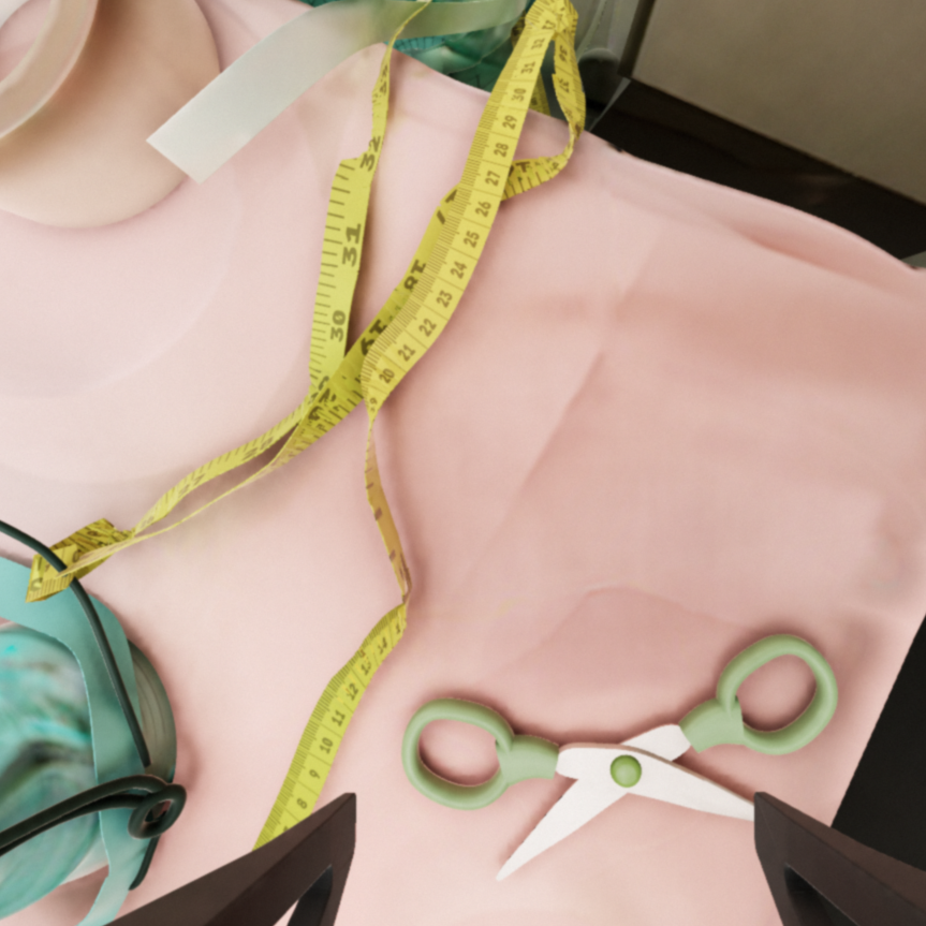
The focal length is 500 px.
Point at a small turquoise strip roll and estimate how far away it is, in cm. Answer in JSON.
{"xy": [78, 748], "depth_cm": 15.1}
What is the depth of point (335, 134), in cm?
17.5
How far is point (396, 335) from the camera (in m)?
0.159
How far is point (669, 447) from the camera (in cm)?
16.9
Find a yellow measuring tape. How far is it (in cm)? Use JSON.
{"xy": [482, 189], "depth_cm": 15.5}
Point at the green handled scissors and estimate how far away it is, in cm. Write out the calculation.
Pixel: (599, 781)
Opposite edges: (427, 797), (829, 721)
Apparent span = √((829 − 427)² + (797 − 721)²) = 409 px
Real span ≈ 13.3 cm
Distance = focal length × real span ÷ apparent span = 500 × 13.3 ÷ 409 = 16.3 cm
